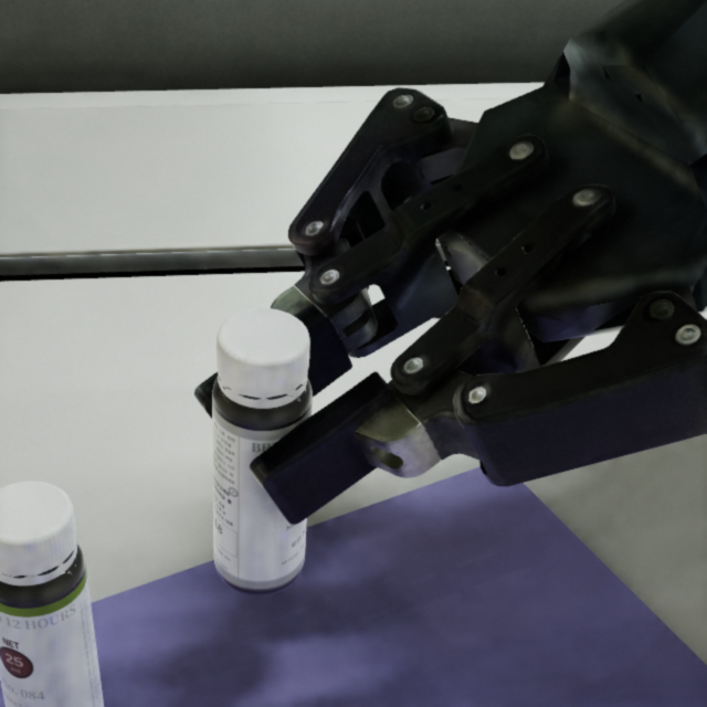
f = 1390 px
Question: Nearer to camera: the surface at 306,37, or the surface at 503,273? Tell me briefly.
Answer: Going with the surface at 503,273.

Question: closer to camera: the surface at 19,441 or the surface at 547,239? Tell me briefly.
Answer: the surface at 547,239

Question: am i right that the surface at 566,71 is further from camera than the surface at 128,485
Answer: no

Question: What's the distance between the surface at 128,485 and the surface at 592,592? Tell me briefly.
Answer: I'd say 5.9 inches.

